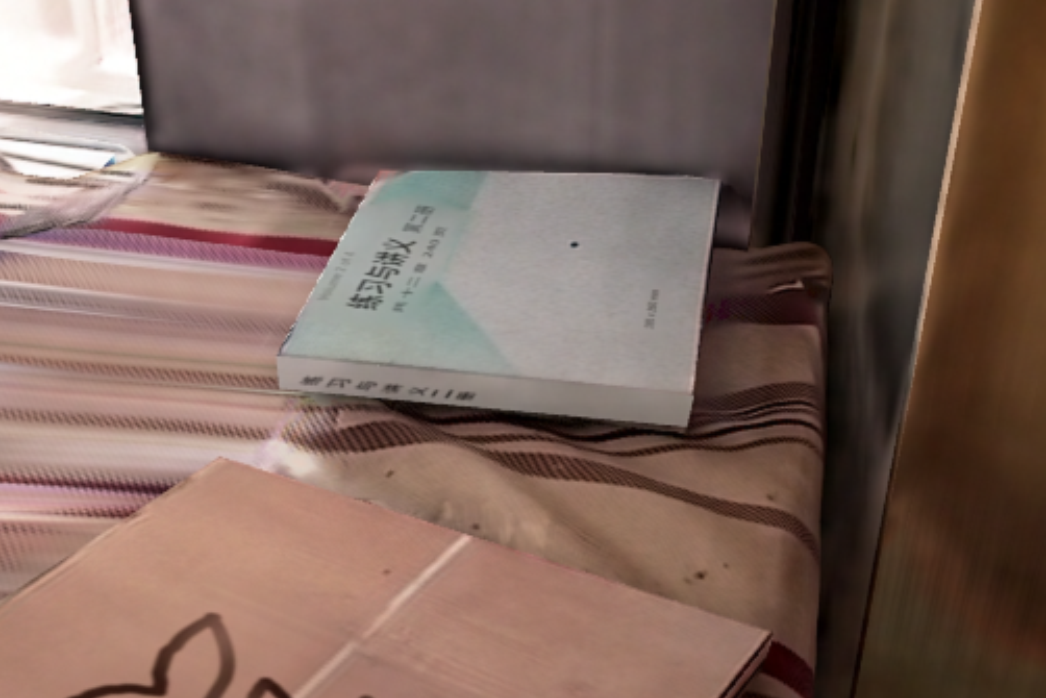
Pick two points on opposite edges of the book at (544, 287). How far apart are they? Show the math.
Actual span ≈ 14.7 cm
Edges: (325, 267), (706, 303)
Span in the image = √((706 − 325)² + (303 − 267)²) = 383 px
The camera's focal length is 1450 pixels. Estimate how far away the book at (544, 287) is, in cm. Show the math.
Distance from the camera = focal length × actual span / span in the image = 1450 × 14.7 / 383 = 55.7 cm
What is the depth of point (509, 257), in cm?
56.5
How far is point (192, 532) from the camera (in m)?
0.425
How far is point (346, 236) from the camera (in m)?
0.577
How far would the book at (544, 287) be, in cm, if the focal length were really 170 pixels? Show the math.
Distance from the camera = focal length × actual span / span in the image = 170 × 14.7 / 383 = 6.5 cm
